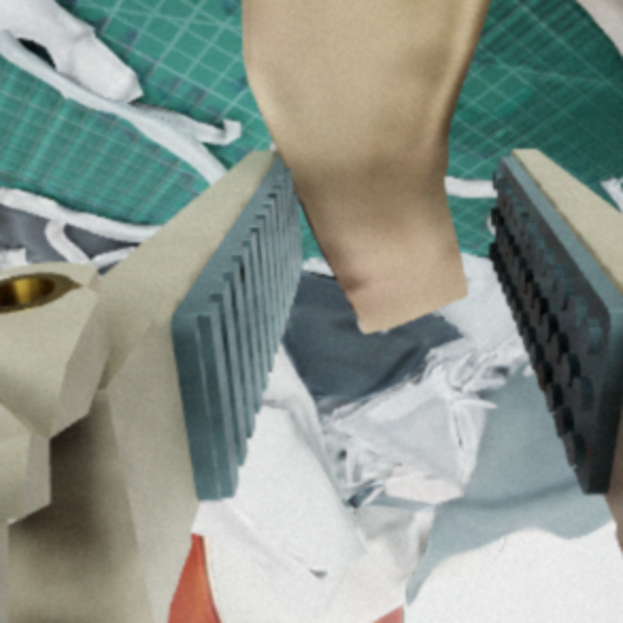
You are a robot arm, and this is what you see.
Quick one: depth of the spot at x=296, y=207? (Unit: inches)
3.9 in
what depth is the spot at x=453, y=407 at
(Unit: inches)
16.1 in
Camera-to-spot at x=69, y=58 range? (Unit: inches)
8.8 in
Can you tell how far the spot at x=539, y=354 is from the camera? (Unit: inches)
2.8 in
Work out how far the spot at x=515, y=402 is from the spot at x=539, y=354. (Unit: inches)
15.3 in
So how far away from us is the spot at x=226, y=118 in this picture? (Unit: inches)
9.9 in
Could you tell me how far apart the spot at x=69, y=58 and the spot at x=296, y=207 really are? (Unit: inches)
6.5 in
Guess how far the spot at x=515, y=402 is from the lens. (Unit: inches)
17.2 in
